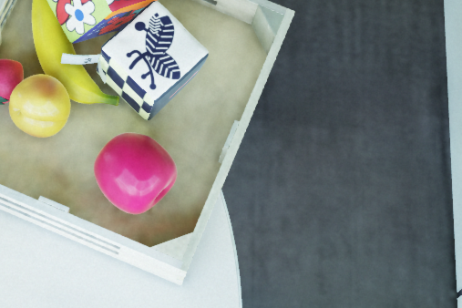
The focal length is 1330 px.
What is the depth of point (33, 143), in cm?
134.0
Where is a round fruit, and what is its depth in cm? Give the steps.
Pixel: (46, 110)
Opposite edges: (18, 83), (61, 127)
Span in the image = sqrt((61 - 18)^2 + (127 - 83)^2) = 62 px
Real span: about 6.1 cm
Distance = focal length * real span / span in the image = 1330 * 6.1 / 62 = 130.9 cm
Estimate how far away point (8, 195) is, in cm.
126.8
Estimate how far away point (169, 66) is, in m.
1.298
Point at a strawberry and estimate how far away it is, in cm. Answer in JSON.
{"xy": [4, 72], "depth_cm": 132.3}
